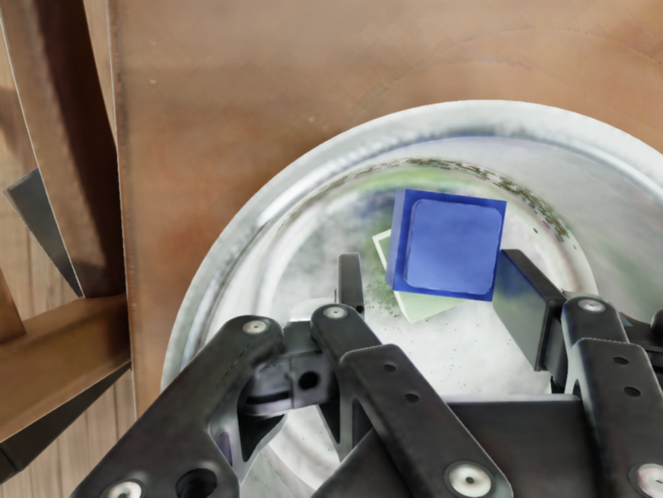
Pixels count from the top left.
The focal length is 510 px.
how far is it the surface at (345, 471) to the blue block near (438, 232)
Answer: 8.8 centimeters.
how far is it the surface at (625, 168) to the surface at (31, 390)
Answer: 18.8 centimeters.
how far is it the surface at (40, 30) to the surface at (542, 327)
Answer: 23.5 centimeters.
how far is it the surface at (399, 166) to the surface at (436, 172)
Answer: 1.5 centimeters.
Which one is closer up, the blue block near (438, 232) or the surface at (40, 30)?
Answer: The blue block near (438, 232).
